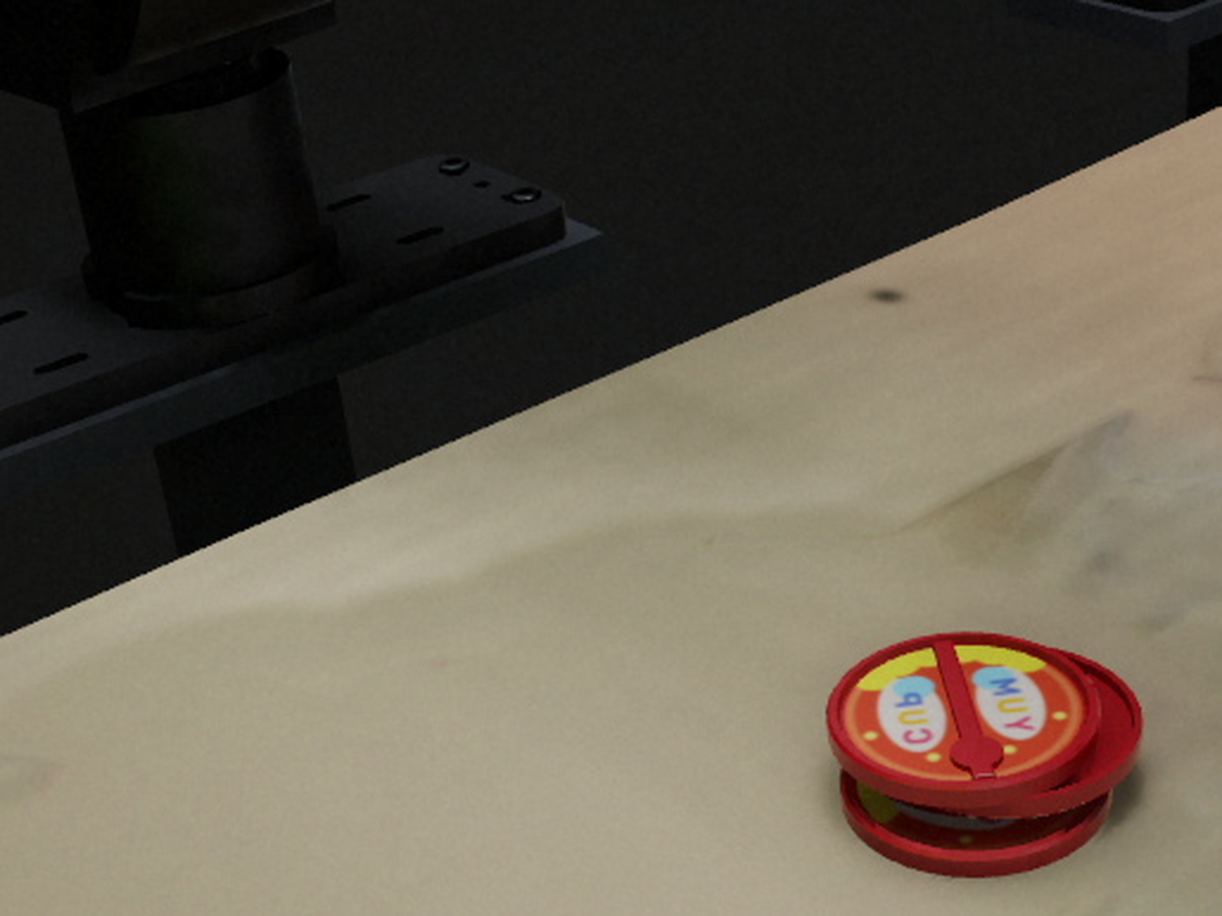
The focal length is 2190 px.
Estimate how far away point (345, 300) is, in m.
0.600
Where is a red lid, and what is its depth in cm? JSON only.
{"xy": [1033, 708], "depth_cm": 39.8}
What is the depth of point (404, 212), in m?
0.644
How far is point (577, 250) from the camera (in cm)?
64.0
